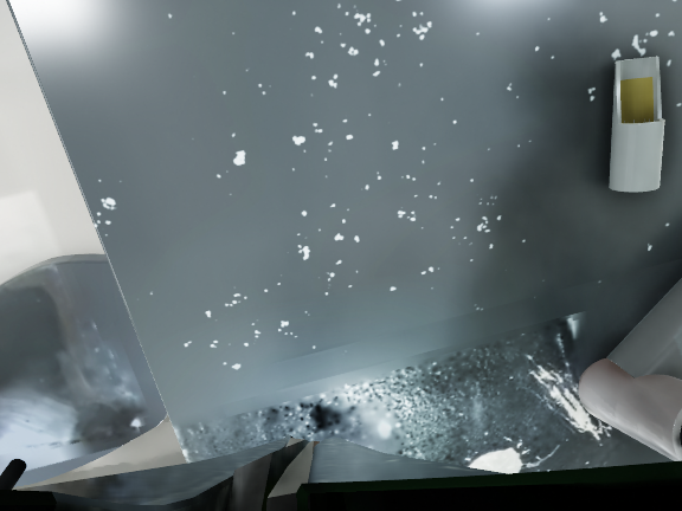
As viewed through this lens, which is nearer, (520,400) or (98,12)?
(98,12)

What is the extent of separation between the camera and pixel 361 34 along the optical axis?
229 millimetres

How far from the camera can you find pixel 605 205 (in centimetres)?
26.6

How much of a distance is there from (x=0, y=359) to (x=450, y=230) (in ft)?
1.427

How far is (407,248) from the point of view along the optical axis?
261mm

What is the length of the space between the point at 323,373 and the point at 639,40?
0.721 feet

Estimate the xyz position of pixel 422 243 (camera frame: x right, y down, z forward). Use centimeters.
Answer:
(4.0, -0.6, 26.1)

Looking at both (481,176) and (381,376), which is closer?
(481,176)

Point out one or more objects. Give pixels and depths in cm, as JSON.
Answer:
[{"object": "short hollow cylinder", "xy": [629, 90], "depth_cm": 24.7}]

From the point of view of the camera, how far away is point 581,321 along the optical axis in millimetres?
285

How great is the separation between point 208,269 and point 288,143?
71 mm

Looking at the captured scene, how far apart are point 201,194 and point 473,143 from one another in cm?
12.9

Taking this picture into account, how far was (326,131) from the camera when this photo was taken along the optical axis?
0.240 meters

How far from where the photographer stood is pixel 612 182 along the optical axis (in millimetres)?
251

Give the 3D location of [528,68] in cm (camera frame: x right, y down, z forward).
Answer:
(8.6, -8.6, 24.1)

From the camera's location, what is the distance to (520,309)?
27.9 cm

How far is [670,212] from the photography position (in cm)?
27.1
